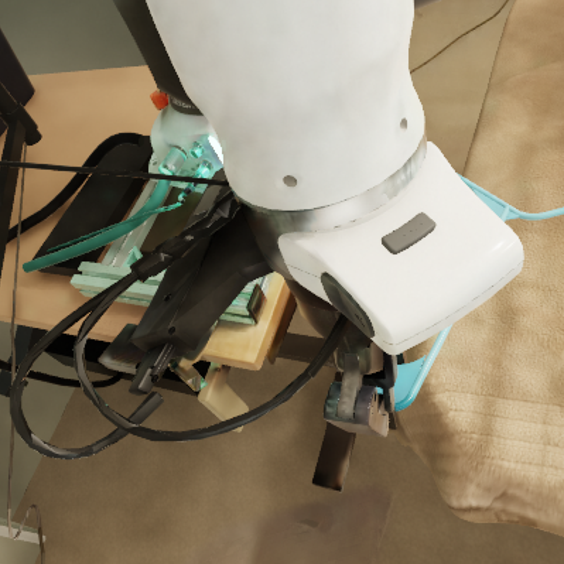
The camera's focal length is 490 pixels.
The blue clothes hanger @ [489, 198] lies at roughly 0.477 meters from the camera.
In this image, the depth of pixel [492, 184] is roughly 0.612 meters.
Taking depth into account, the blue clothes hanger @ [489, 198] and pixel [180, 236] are 0.348 meters apart.
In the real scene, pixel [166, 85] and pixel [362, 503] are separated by 1.132 meters, point to point.
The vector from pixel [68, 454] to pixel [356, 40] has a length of 0.199 meters.
